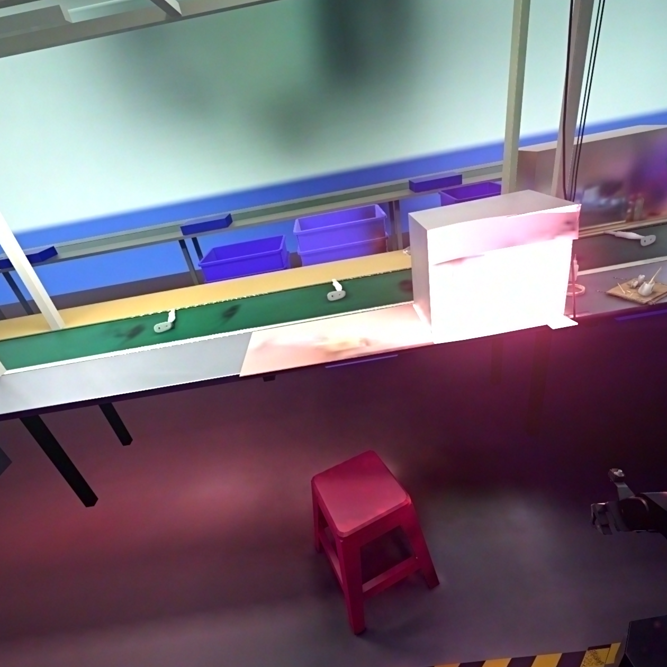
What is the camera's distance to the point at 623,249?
1.67 meters

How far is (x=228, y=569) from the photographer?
1.58 metres

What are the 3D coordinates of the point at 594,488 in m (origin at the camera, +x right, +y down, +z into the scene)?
(1.124, 0.670, 1.613)

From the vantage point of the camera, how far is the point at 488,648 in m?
1.21

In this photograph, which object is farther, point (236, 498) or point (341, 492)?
point (236, 498)

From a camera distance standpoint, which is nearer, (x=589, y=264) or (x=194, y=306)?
(x=589, y=264)

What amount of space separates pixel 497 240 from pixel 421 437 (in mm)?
1229

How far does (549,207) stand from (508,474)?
1.22 m

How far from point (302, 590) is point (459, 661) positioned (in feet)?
1.92

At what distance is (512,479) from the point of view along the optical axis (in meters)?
1.72

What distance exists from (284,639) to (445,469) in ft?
3.20

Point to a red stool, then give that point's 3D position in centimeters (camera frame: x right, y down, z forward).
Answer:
(369,506), at (11.8, 56.0, 121.4)

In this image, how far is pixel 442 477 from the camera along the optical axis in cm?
179.0

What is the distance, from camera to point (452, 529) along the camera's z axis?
1.56m

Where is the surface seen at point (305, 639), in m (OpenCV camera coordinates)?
(-0.097, 1.072, 1.313)

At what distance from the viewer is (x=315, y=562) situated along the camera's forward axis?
1.54 meters

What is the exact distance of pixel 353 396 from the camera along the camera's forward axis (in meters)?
2.43

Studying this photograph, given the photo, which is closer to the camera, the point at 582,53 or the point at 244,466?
the point at 582,53
